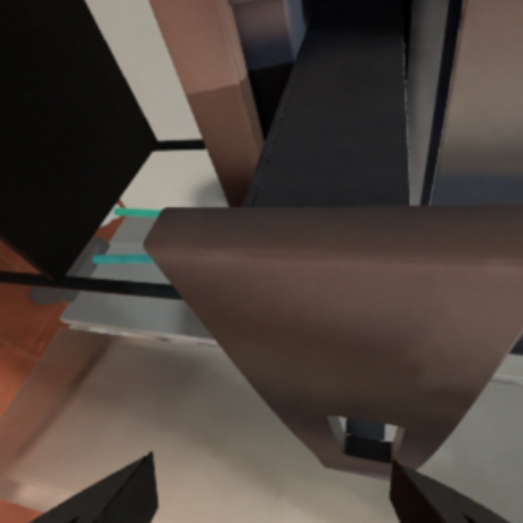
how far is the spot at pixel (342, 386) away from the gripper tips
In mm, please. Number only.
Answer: 30
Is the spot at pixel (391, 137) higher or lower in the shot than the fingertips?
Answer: higher
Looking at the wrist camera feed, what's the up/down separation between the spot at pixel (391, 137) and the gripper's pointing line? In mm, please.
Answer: up: 81
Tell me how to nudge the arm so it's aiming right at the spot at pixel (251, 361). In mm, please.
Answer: left: 7; up: 18
